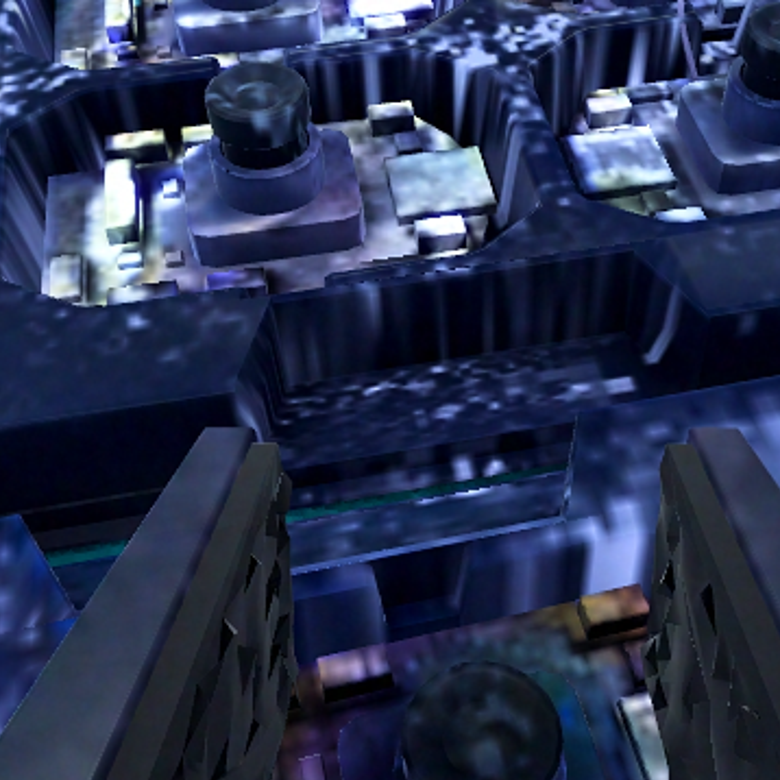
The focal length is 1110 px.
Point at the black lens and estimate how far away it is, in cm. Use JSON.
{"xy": [260, 112], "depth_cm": 14.8}
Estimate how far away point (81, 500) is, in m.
0.14
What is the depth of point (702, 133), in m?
0.17
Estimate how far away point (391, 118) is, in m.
0.18
